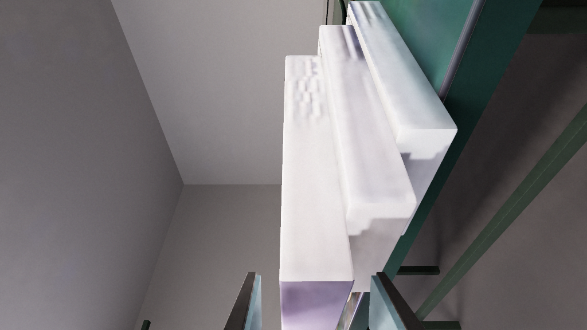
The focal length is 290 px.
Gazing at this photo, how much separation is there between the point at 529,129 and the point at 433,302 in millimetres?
806

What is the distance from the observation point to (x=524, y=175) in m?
1.042

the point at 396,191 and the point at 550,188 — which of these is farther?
the point at 550,188

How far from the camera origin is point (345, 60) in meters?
0.216

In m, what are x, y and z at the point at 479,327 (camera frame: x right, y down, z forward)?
(0.822, 0.718, 1.299)

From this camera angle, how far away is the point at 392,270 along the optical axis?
1.078 feet

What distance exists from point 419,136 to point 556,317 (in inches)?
46.49

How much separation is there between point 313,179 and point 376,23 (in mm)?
166

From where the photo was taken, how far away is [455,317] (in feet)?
4.894

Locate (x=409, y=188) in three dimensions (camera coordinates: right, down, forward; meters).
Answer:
(0.052, 0.011, 0.133)

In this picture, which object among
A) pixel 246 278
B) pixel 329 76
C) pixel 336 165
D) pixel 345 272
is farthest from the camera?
pixel 329 76

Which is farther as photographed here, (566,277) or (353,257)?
(566,277)

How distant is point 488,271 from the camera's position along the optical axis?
1.236 m

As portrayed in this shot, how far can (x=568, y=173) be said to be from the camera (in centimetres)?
87.5

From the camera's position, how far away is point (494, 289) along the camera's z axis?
3.930 ft

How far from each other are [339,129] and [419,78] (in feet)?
0.219

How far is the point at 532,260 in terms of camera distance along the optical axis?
39.78 inches
